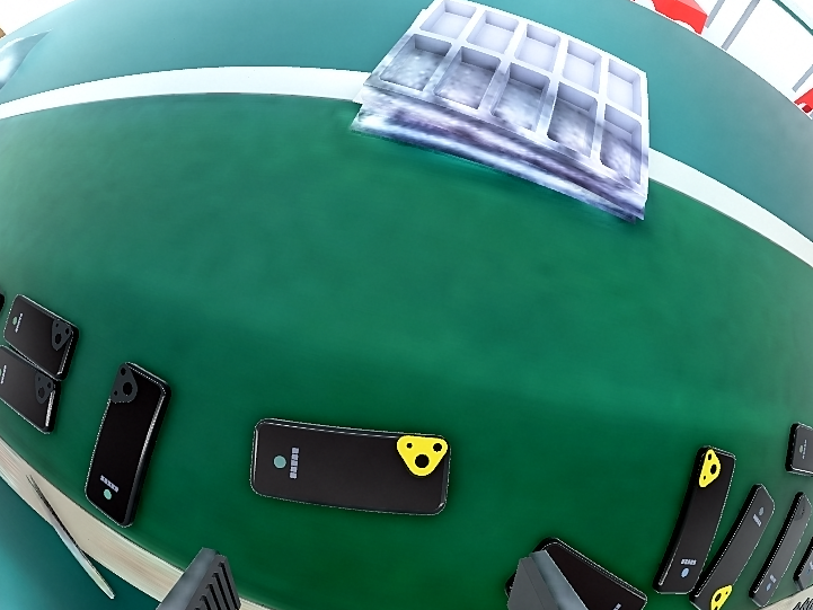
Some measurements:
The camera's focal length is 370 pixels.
**Question:** how much do we shift the wrist sideways to center the fingers on the black phone cover at (x=116, y=436)
**Answer:** left by 7 in

**Question:** What two moves in the plane perpendicular to the gripper's axis would put the TCP in line with the metal tweezers?
**Answer:** left by 9 in, then down by 5 in

**Question:** Between the yellow triangular plate at (x=417, y=445) and the white tray at (x=476, y=94), which sits closer to the tool tip?
**Answer:** the yellow triangular plate

**Question:** Looking at the gripper, is the surface at (x=510, y=371) off to its left or its right?
**Answer:** right

**Question:** How far must the end effector travel sideways and vertically to aim directly at the surface at (x=78, y=364)?
**Answer:** left by 9 in, then up by 1 in

**Question:** Is the fingertip distance to the surface at (x=177, y=523) shorter than 3 in?
**Answer:** no

